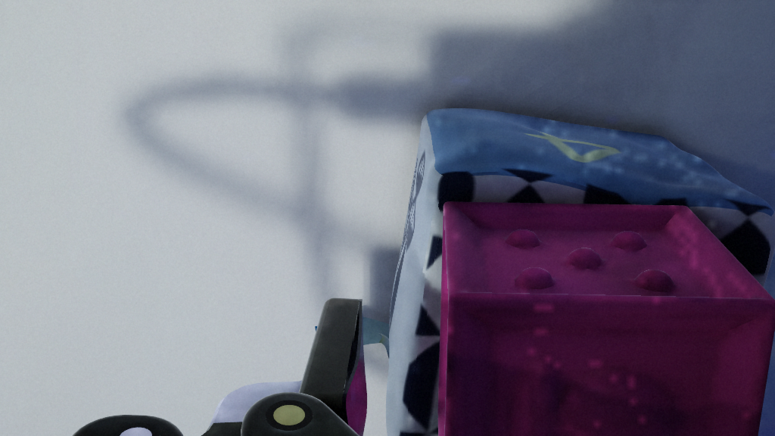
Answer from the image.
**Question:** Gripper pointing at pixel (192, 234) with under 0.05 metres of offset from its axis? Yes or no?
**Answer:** no

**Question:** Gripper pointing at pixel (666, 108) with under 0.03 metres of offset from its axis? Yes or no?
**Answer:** no

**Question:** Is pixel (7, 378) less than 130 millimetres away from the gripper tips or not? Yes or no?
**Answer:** no

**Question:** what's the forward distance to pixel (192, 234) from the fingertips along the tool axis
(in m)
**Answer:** Something like 0.111 metres.

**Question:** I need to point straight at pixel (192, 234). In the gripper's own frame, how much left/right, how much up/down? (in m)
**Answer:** The gripper should go 0.104 metres to the left and 0.025 metres down.

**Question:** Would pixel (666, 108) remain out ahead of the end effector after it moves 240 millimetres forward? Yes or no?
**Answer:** no

